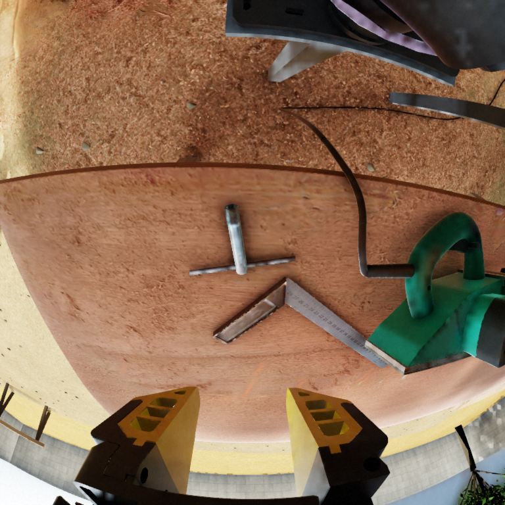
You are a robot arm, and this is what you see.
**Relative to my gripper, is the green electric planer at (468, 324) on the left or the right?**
right

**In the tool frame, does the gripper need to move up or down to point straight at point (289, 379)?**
down

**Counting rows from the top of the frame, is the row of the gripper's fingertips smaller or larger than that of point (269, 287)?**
larger

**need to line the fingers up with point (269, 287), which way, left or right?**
right

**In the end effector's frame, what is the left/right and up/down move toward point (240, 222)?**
1 centimetre to the left / 8 centimetres up

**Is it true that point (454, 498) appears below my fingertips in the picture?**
yes

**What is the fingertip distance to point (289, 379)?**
around 31 centimetres

